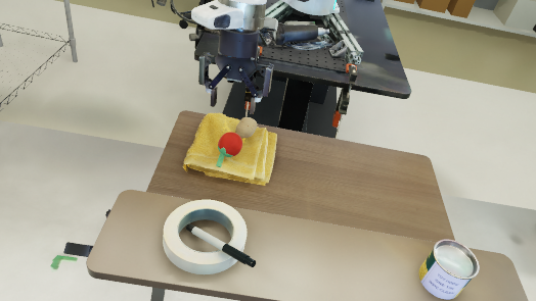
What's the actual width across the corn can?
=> 85 mm wide.
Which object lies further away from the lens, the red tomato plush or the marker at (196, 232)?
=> The red tomato plush.
